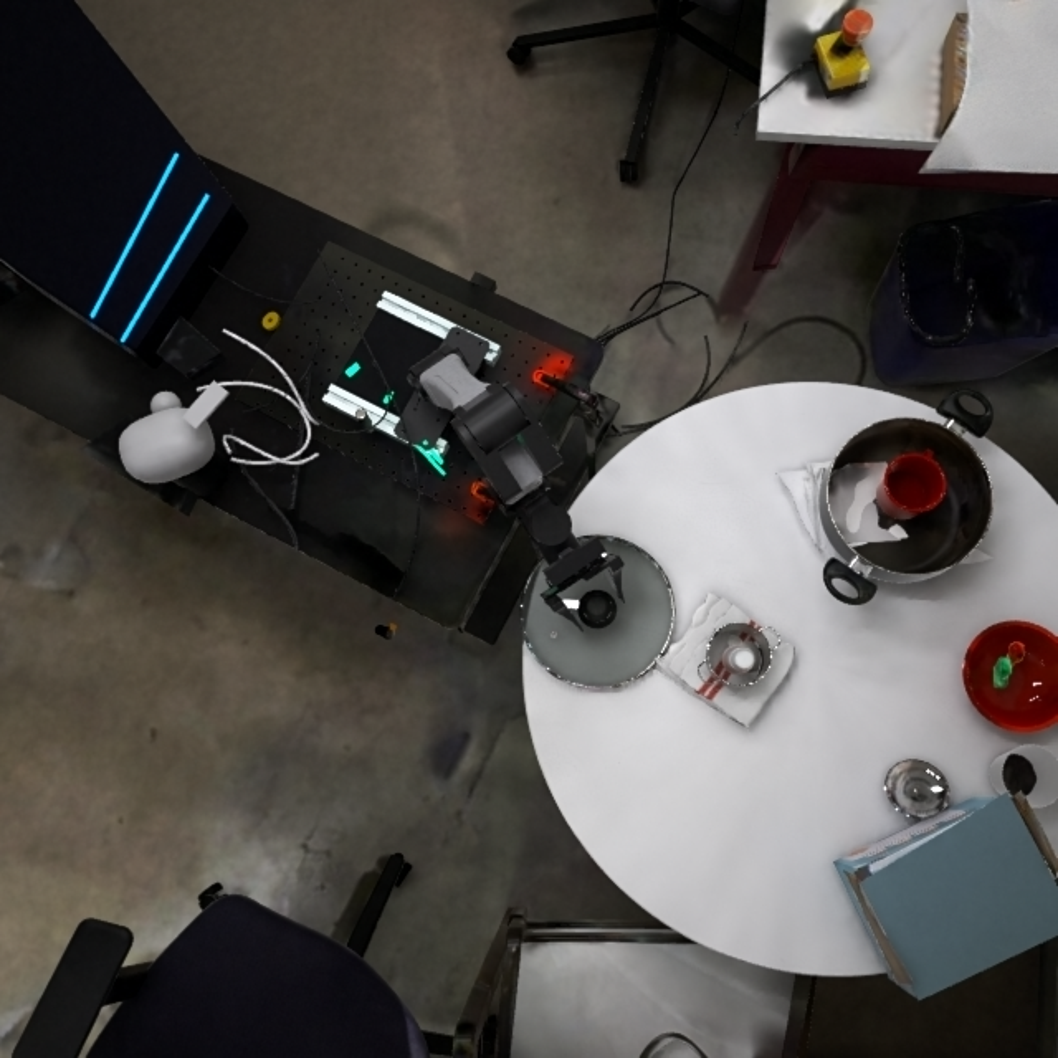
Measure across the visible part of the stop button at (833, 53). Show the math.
Real size ~ 9.2 cm
Edge pixels: (811, 52), (865, 56)
Size in the image = sqrt((865 - 811)**2 + (56 - 52)**2) = 54 px
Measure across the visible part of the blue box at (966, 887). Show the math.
Real size ~ 27.5 cm
Edge pixels: (868, 934), (1052, 847)
Size in the image = sqrt((1052 - 868)**2 + (934 - 847)**2) = 204 px
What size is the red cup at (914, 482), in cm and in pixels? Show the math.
Real size ~ 10.6 cm
Edge pixels: (878, 501), (941, 469)
Size in the image = sqrt((941 - 878)**2 + (501 - 469)**2) = 71 px
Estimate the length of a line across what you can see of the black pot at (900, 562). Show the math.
Real size ~ 25.2 cm
Edge pixels: (878, 421), (940, 573)
Size in the image = sqrt((940 - 878)**2 + (573 - 421)**2) = 164 px
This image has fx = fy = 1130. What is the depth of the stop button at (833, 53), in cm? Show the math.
Distance from the camera = focal length * real size / size in the image = 1130 * 9.2 / 54 = 192.5 cm
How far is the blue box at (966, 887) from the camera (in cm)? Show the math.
Distance from the camera = focal length * real size / size in the image = 1130 * 27.5 / 204 = 152.3 cm
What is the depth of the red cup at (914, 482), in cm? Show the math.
Distance from the camera = focal length * real size / size in the image = 1130 * 10.6 / 71 = 168.7 cm
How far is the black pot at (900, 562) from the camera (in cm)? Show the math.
Distance from the camera = focal length * real size / size in the image = 1130 * 25.2 / 164 = 173.6 cm
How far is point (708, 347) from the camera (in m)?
2.62
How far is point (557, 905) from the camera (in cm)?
240.1
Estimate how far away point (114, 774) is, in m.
2.52
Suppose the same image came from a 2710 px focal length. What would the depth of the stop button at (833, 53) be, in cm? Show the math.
Distance from the camera = focal length * real size / size in the image = 2710 * 9.2 / 54 = 461.7 cm
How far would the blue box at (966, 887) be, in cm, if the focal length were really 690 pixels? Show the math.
Distance from the camera = focal length * real size / size in the image = 690 * 27.5 / 204 = 93.0 cm
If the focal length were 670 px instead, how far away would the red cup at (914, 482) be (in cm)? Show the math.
Distance from the camera = focal length * real size / size in the image = 670 * 10.6 / 71 = 100.0 cm
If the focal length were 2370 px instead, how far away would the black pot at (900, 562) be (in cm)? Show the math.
Distance from the camera = focal length * real size / size in the image = 2370 * 25.2 / 164 = 364.2 cm
